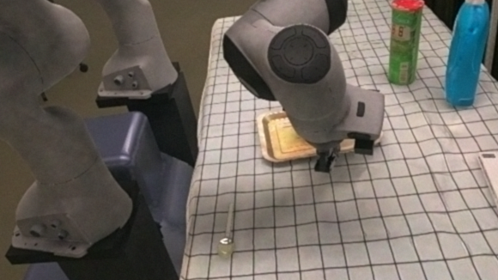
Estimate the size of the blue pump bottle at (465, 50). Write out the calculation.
Real size ≈ 21.9 cm
Opposite edges: (455, 106), (475, 4)
Size in the image = √((475 - 455)² + (106 - 4)²) = 104 px
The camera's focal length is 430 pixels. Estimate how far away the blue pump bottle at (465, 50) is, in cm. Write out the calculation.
Depth = focal length × real size / size in the image = 430 × 21.9 / 104 = 90.5 cm
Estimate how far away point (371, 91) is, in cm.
58.8
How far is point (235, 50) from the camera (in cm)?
53.7
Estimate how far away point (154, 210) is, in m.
1.055
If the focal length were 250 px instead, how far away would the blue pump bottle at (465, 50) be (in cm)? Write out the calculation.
Depth = focal length × real size / size in the image = 250 × 21.9 / 104 = 52.6 cm
